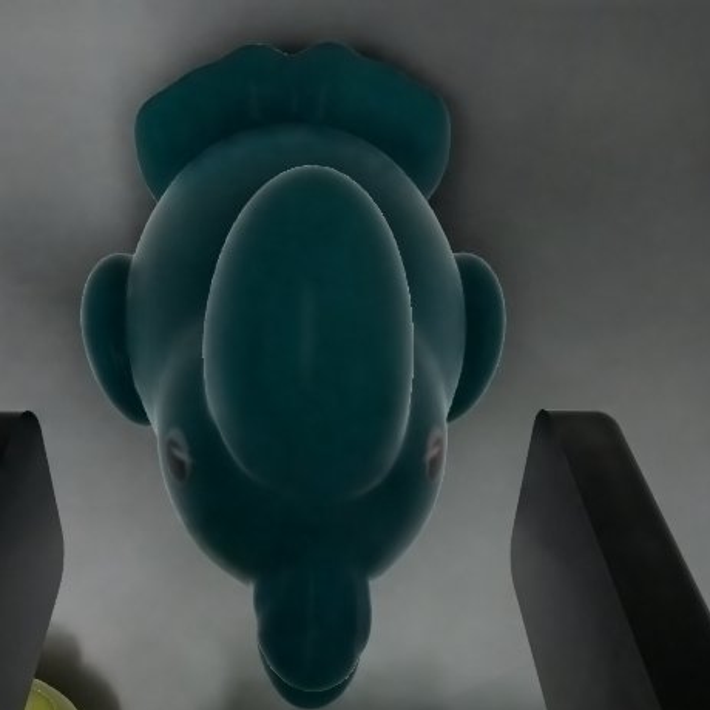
- Need the left-right offset of point 425,581 wrt the fingertips. Measure in meters.
- 0.028 meters to the right
- Which way, and how far, should the hand shift sideways to be centered on point 169,630? Measure in meters.
- 0.026 meters to the left
- How much more must the gripper move forward for its fingers to be level with point 425,581? Measure in meters.
- roughly 0.057 meters
- Compute the distance along the gripper's forward axis from the finger tips to point 169,630. Measure in meters.
- roughly 0.058 meters
